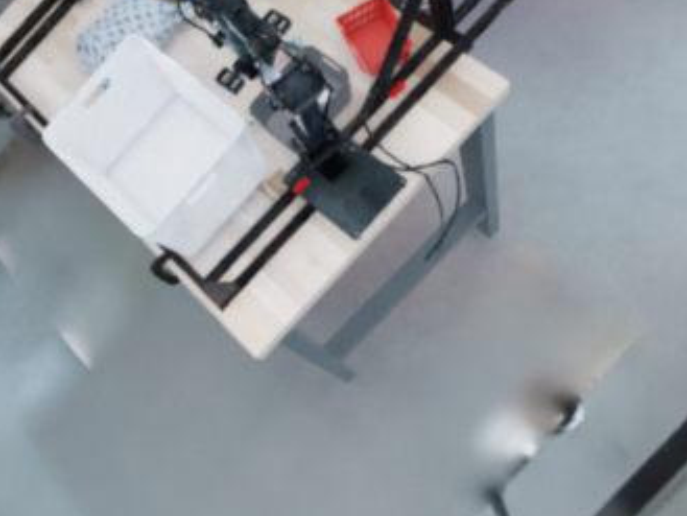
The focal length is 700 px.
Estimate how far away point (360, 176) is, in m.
1.413
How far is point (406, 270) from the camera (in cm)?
196.1
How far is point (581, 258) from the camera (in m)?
2.045
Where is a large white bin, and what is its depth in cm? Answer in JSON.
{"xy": [147, 168], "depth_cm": 161.7}
